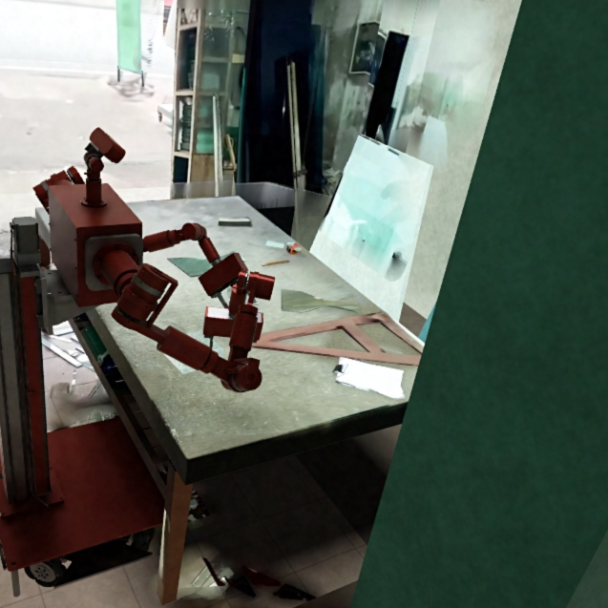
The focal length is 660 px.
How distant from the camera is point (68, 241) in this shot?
5.609 feet

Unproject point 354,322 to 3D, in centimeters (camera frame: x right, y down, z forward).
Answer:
(19.8, 7.1, 257.5)

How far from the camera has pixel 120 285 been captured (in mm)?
1535

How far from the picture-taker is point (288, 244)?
121.84 inches

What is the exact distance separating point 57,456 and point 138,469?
11.28 inches

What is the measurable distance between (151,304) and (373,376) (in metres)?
0.987

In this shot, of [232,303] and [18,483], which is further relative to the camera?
[18,483]

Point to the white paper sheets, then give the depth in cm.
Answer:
[376,384], 221.9 cm

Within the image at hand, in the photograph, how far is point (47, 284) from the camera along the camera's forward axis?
5.891 ft

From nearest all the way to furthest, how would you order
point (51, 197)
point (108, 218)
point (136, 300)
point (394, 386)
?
point (136, 300) → point (108, 218) → point (51, 197) → point (394, 386)

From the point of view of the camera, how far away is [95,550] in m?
2.111

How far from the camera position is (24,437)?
6.442 ft

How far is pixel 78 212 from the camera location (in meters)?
1.696

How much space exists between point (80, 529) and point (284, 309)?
3.554 ft

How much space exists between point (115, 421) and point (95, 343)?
1.192 ft

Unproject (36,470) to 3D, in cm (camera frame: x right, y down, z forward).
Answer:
(-82.1, 51.0, 199.1)

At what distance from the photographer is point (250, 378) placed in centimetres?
160.2

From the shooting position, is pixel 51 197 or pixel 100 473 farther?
pixel 100 473
